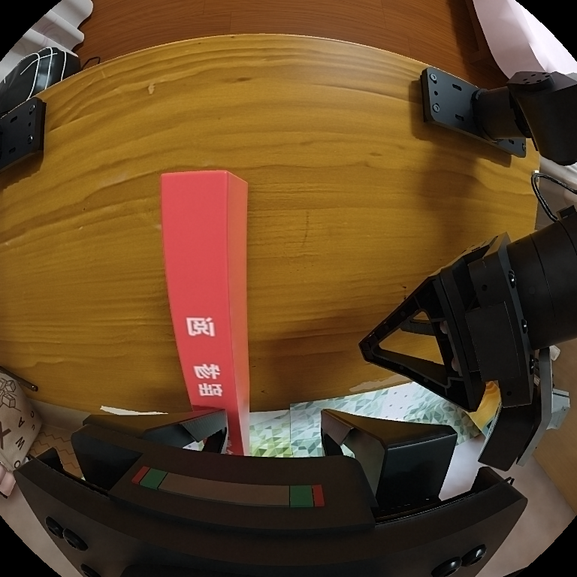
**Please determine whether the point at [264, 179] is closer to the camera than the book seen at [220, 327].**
No.

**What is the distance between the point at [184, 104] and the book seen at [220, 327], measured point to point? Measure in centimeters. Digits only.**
22.1

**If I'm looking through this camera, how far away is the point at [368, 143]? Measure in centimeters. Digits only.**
22.1

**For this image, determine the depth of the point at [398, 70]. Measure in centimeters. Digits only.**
18.8

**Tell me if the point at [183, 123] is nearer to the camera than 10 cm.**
No.

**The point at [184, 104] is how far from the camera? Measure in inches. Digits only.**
7.2

